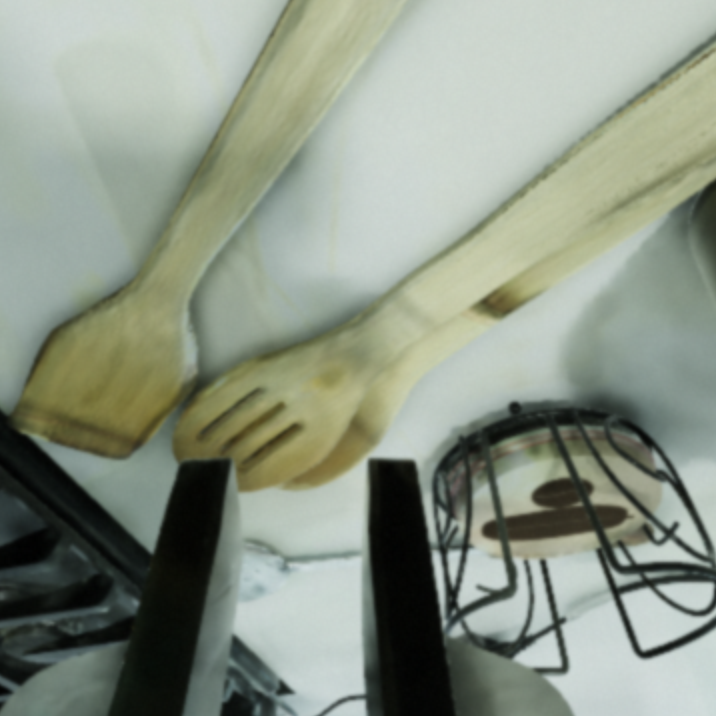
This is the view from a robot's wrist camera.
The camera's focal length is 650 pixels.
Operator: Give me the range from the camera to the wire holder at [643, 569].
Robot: Around 252 mm.
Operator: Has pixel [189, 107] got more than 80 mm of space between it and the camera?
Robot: Yes.
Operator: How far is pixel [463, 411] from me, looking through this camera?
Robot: Around 317 mm.
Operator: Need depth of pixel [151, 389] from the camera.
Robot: Around 280 mm.
